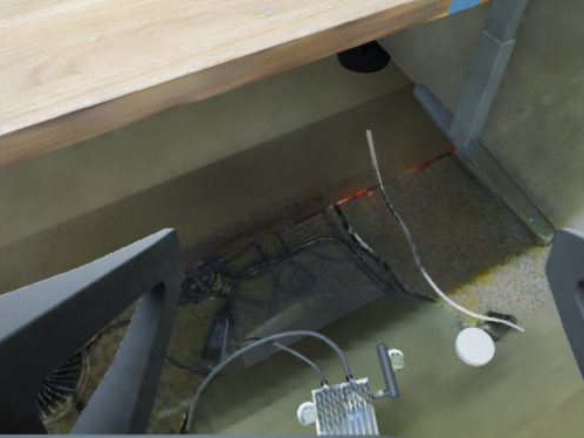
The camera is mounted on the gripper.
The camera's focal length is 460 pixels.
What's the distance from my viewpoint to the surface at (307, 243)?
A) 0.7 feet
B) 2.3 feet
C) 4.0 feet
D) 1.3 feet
C
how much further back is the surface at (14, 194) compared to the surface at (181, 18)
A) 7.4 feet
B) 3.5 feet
B
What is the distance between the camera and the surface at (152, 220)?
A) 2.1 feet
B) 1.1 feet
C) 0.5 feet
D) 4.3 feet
D
